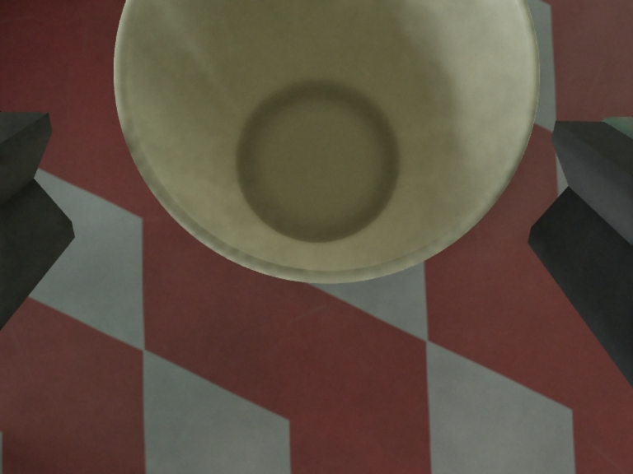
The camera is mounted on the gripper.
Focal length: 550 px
How far past the fingertips, in the pointing direction, is the spot at pixel (197, 185) in inches? Just the number.
Answer: 0.2
The spot at pixel (366, 216), left or right of the fingertips, and how much in inches? Just the number. Positive means right.
Answer: +0.7
I want to know the distance between the gripper fingertips and the spot at pixel (80, 351). Give it in inches. Just the number.
Answer: 4.4
left/right + up/down from the gripper axis to the spot at pixel (197, 185)
Give it in inches. Just the number. Positive means right and down.
Answer: [-0.8, +0.3]
Tell me the distance from the viewpoint to the spot at pixel (366, 216). Give it in inches. Just the number.
Answer: 6.7
